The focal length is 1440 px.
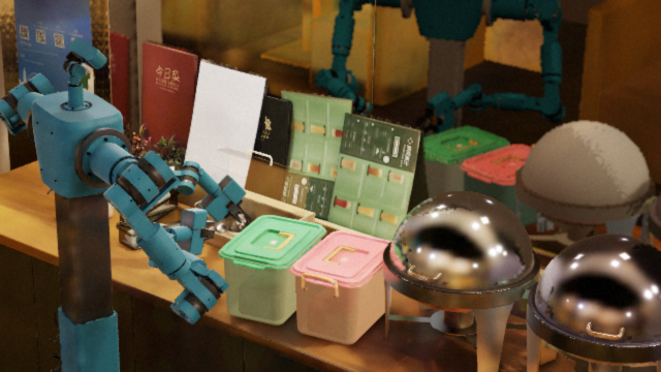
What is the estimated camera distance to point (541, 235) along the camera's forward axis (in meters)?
4.523

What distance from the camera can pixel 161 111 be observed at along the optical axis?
17.576 ft

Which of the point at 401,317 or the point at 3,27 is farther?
the point at 3,27

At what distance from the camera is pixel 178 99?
528.7cm

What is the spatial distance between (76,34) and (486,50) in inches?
66.38

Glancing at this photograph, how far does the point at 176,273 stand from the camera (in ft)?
12.973

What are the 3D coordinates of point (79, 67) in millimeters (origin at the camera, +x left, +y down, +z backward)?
(709, -334, -4064)

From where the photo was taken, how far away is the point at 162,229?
391.9cm

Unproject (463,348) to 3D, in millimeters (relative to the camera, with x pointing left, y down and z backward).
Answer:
(-396, 486, -4300)

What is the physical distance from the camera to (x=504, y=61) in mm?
4414

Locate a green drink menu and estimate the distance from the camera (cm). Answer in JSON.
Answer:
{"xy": [384, 168], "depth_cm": 477.5}

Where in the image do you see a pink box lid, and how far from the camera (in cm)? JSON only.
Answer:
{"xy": [343, 260], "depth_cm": 436.3}

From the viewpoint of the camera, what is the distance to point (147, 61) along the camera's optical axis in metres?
5.335

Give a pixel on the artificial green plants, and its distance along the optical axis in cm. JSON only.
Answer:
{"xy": [164, 143], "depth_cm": 532.3}

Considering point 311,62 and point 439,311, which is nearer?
point 439,311

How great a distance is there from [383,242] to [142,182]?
3.087ft

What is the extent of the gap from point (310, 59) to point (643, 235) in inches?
50.90

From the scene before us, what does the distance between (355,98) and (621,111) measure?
969 mm

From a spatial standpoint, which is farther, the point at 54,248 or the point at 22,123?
the point at 54,248

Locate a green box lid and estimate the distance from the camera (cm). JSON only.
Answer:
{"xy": [274, 233], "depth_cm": 454.2}

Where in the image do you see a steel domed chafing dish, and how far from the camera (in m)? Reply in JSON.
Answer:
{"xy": [485, 262], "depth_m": 4.045}

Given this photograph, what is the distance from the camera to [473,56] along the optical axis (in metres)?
4.476
